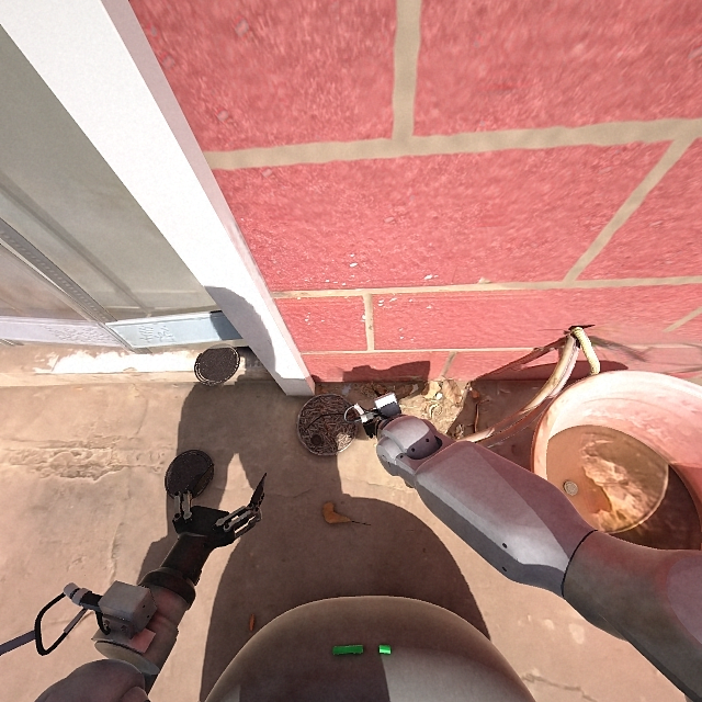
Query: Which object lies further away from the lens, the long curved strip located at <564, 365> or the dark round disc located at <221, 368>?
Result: the dark round disc
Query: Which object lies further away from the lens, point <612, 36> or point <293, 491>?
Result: point <293, 491>
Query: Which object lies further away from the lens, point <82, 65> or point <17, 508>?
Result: point <17, 508>
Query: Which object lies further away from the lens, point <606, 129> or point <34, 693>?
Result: point <34, 693>
